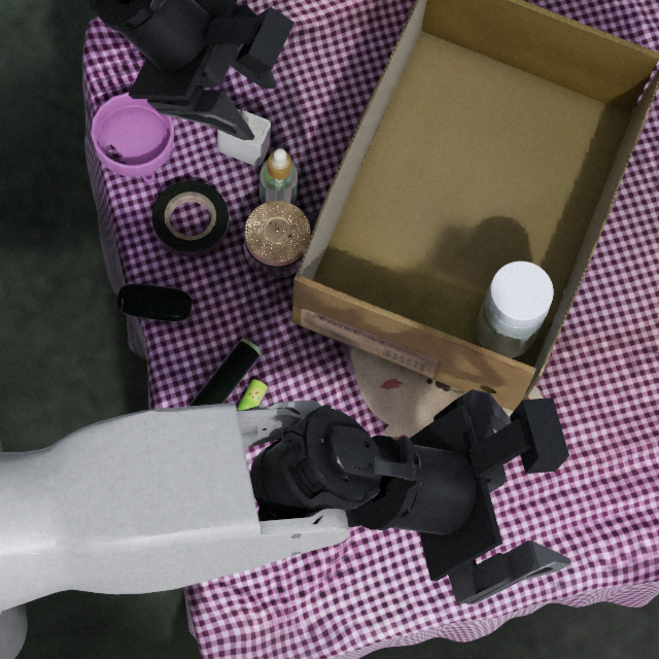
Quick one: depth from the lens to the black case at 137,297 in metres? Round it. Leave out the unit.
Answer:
1.6
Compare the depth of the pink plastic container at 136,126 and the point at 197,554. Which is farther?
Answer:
pink plastic container at 136,126
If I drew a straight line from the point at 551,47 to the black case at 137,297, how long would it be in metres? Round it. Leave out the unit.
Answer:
0.4
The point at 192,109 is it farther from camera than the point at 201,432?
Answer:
Yep.
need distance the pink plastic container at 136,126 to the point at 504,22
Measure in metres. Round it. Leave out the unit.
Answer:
0.3
